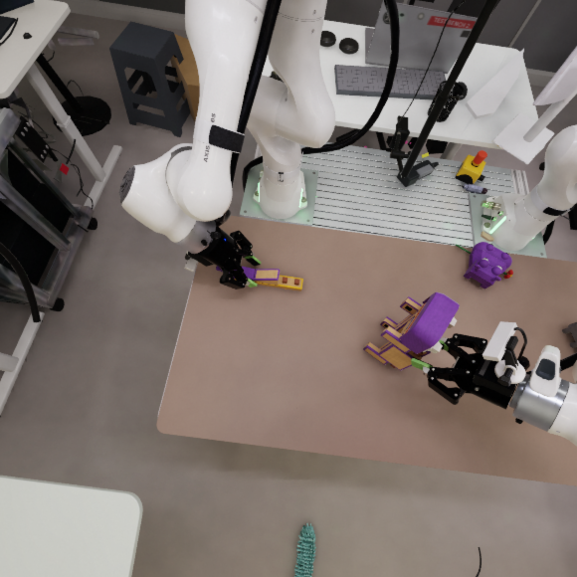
(1) i need the depth for the purple toy block near [440, 313]
Solution: Somewhere near 0.56 m.
(2) What's the physical length of the purple toy block near [440, 313]?
Solution: 0.12 m, roughly.
(3) Of the grey stool near [140, 45] and the keyboard near [348, 85], which has the smaller depth?
Solution: The keyboard sits closer.
